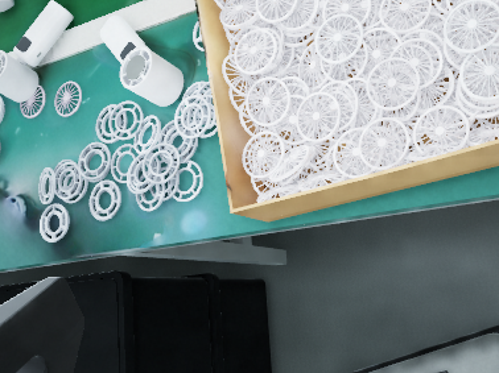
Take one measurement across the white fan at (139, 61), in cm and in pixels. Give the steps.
Real size ≈ 5.5 cm
Opposite edges: (121, 82), (150, 50)
Apparent size = √((150 - 121)² + (82 - 50)²) = 43 px
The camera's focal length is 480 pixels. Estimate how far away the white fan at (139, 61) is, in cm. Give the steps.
Distance from the camera = focal length × real size / apparent size = 480 × 5.5 / 43 = 61.4 cm
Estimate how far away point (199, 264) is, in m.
1.473
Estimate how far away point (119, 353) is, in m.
0.851
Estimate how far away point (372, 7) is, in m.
0.490
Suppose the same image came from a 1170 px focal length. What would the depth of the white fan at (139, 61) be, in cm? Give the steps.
Distance from the camera = focal length × real size / apparent size = 1170 × 5.5 / 43 = 149.7 cm
